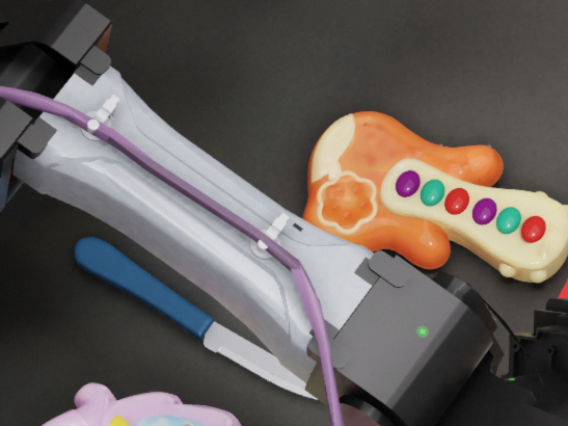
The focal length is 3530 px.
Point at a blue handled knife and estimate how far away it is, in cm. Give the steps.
Location: (177, 309)
Endpoints: (76, 243), (306, 396)
Size in pixels = √((306 - 76)² + (396 - 243)²) = 276 px
Physical size ≈ 17.0 cm
Depth = focal length · physical size / size in pixels = 3530 · 17.0 / 276 = 217.4 cm
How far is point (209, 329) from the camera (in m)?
2.054
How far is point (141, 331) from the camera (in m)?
2.062
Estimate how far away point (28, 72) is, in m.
1.771
